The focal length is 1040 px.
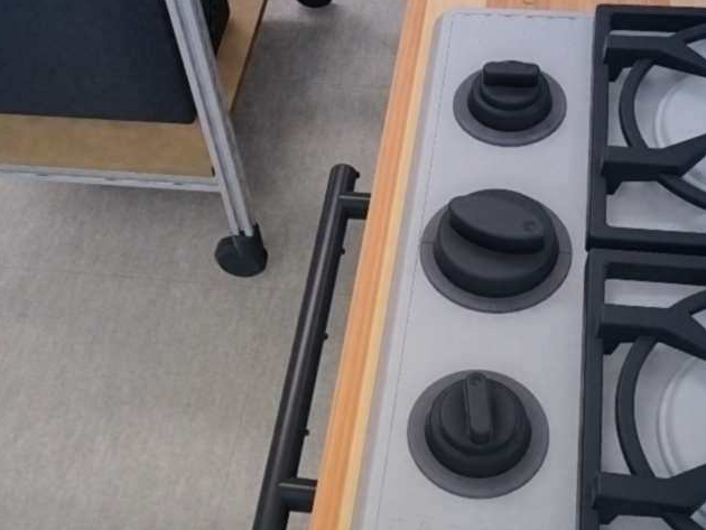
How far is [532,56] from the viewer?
1.525ft

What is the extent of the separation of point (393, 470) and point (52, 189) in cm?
91.3

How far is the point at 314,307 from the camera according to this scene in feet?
1.56

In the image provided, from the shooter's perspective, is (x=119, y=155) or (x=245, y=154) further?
(x=245, y=154)

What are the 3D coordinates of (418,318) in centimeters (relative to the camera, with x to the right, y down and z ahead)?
(2.4, 2.0, 38.8)

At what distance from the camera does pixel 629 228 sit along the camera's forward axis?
15.44 inches

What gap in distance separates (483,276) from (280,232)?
2.442 feet

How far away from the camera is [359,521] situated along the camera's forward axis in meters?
0.34

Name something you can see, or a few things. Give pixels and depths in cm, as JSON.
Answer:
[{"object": "knob", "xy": [502, 102], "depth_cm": 43.0}, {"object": "black bar handle", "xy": [278, 490], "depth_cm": 42.3}]

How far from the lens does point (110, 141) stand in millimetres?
975

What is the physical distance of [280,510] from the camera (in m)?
0.42

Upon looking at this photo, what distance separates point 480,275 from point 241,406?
64.3 cm

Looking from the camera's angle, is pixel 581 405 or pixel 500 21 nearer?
pixel 581 405

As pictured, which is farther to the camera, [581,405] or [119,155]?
[119,155]

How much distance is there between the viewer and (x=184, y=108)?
957mm

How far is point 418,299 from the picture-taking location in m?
0.39

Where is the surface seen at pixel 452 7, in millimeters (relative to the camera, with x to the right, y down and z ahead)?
(48, -126, 507)

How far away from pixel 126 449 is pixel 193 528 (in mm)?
107
